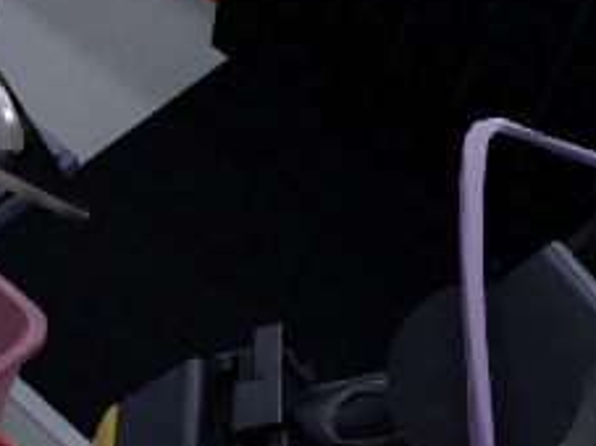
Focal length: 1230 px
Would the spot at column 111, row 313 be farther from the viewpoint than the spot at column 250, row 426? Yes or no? yes
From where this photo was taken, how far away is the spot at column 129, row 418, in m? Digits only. 0.46
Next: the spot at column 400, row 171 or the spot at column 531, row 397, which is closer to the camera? spot at column 531, row 397
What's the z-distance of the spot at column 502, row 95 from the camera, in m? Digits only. 1.90
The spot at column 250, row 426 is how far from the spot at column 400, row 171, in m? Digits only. 1.81
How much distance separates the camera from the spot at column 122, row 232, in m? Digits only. 2.05
